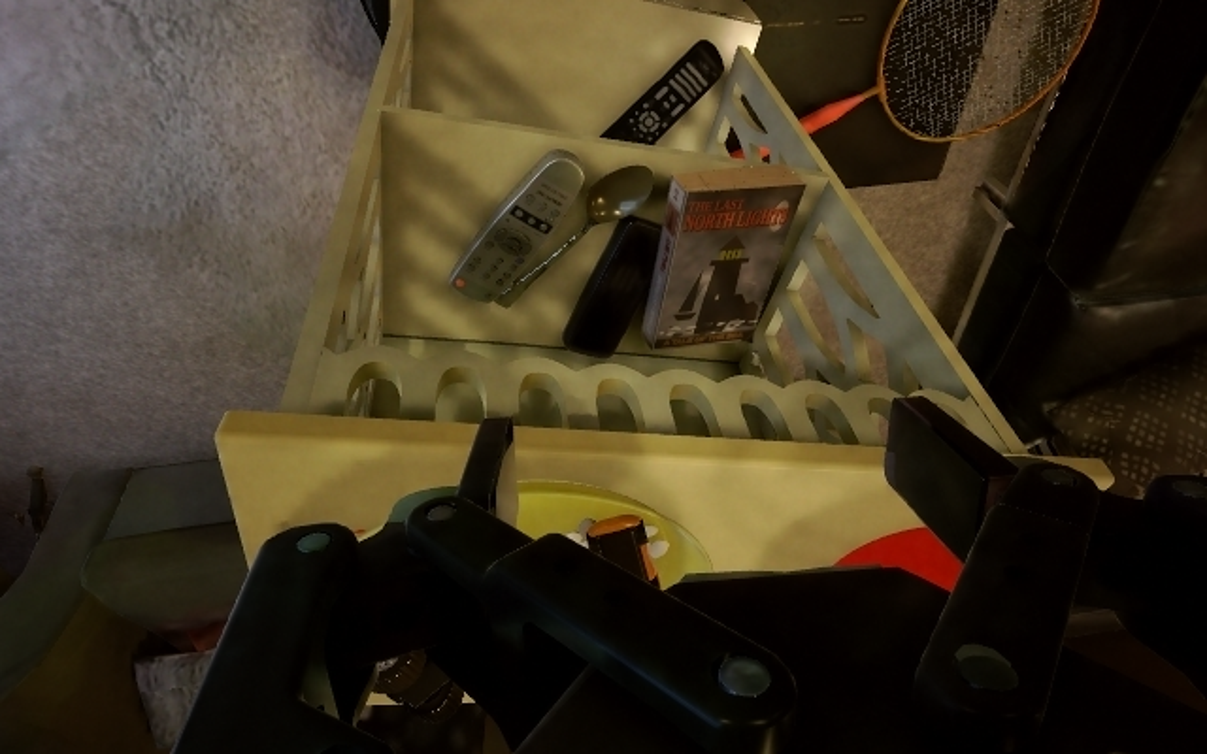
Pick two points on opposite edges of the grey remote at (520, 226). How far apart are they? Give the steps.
Actual span: about 5.0 cm
Endpoints: (496, 208), (544, 244)
Apparent span = sqrt((544 - 496)^2 + (244 - 208)^2) = 60 px
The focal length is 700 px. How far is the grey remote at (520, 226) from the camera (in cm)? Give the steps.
Distance from the camera = focal length * actual span / apparent span = 700 * 5.0 / 60 = 58.3 cm
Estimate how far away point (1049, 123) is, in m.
1.32
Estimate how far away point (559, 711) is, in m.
0.08
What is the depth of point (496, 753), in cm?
185.0
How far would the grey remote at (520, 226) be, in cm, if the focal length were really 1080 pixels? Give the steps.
Distance from the camera = focal length * actual span / apparent span = 1080 * 5.0 / 60 = 90.0 cm
